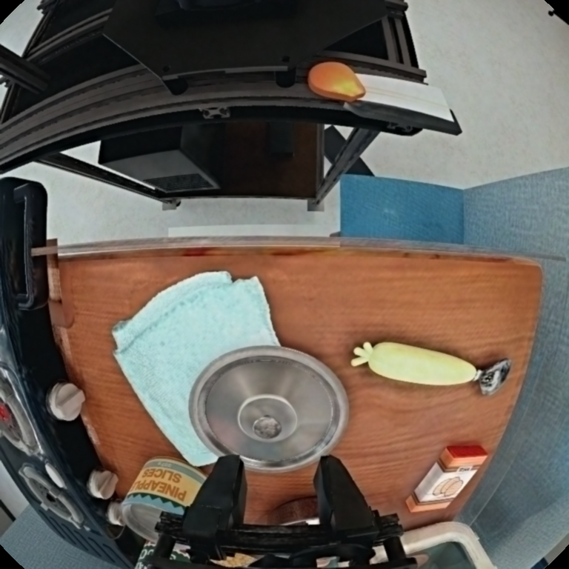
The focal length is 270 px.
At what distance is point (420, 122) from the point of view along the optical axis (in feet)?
0.436

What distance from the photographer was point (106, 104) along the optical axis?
135 millimetres

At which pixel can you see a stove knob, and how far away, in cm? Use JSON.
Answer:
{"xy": [70, 398], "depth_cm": 13.9}

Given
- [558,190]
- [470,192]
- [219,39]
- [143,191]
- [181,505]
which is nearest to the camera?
[219,39]

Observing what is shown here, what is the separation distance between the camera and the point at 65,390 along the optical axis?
139 millimetres

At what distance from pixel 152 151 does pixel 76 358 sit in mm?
322

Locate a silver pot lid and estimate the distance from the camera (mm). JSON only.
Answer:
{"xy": [251, 421], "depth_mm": 147}

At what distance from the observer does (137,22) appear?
0.096 m

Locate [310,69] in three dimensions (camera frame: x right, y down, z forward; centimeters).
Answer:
(1.6, -13.7, 12.9)

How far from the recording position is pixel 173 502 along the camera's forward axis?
0.123m

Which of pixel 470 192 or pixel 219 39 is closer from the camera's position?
pixel 219 39

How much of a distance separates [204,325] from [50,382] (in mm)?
139

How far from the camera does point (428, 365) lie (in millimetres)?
131

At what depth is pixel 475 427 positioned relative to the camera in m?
0.163

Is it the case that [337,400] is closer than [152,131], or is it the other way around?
[337,400]

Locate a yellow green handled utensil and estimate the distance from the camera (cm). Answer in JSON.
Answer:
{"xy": [424, 362], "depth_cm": 13.2}

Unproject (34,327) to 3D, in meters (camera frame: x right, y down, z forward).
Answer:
(-0.177, 0.030, 0.127)

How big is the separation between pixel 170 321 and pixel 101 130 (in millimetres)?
186

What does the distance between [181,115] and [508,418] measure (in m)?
0.392

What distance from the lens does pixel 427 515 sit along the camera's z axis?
0.596 feet
